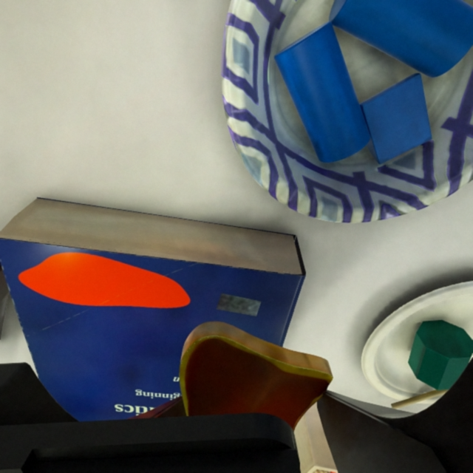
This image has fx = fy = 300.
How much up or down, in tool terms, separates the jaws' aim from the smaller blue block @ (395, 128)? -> Up: 0.120 m.
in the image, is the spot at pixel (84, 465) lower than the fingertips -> Yes.
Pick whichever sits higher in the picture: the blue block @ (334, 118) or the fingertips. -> The blue block @ (334, 118).
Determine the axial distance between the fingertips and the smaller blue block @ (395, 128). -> Roughly 0.065 m.
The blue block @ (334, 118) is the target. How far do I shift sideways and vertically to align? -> Right: 0.042 m, up: 0.125 m.
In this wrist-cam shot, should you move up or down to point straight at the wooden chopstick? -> Down.
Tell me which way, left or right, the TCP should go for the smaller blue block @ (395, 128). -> Right.
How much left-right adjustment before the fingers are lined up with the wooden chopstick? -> Right: 0.153 m.
